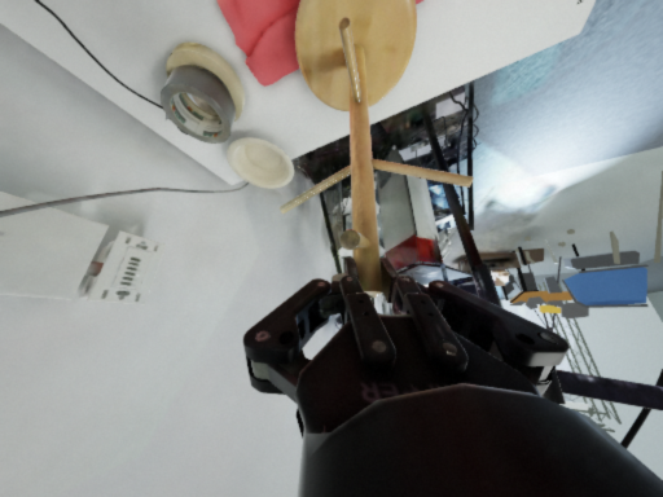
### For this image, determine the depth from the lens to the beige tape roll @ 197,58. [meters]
0.300

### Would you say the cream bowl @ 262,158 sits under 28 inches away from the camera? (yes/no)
Yes.

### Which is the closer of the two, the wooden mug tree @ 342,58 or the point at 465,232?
wooden mug tree @ 342,58

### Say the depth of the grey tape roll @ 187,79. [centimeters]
29.3

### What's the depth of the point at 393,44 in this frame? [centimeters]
26.4

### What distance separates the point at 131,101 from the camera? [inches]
14.9

